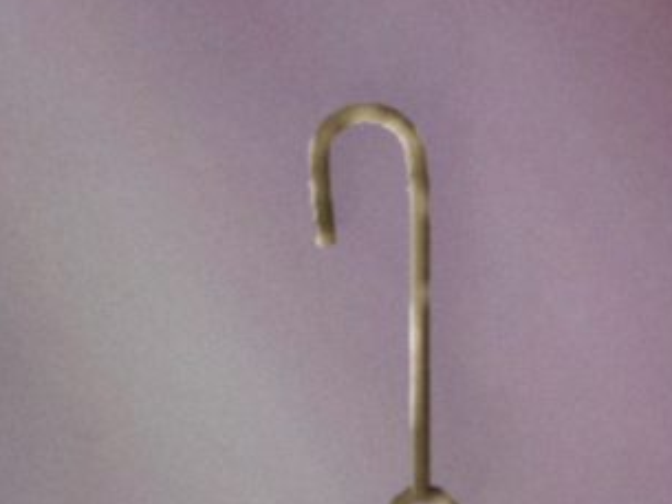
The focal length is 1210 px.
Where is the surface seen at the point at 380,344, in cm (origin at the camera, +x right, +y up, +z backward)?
(0.5, -1.0, -13.0)

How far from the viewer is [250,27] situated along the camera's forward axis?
0.399 feet

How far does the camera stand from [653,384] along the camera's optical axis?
0.417 ft

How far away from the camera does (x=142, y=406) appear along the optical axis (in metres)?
0.136

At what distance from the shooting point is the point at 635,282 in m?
0.124

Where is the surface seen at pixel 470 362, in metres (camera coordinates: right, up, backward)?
(0.014, -0.012, -0.129)

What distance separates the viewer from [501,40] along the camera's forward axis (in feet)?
0.388

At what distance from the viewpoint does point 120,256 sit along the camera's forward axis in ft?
0.430

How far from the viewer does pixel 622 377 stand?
0.127 m

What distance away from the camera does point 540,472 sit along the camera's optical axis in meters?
0.132

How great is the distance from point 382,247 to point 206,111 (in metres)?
0.023

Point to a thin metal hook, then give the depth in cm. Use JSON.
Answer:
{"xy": [404, 124], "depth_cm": 12.1}

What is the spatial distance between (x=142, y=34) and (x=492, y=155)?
1.45 inches

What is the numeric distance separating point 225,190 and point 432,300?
24 mm

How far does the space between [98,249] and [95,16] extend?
0.024 meters
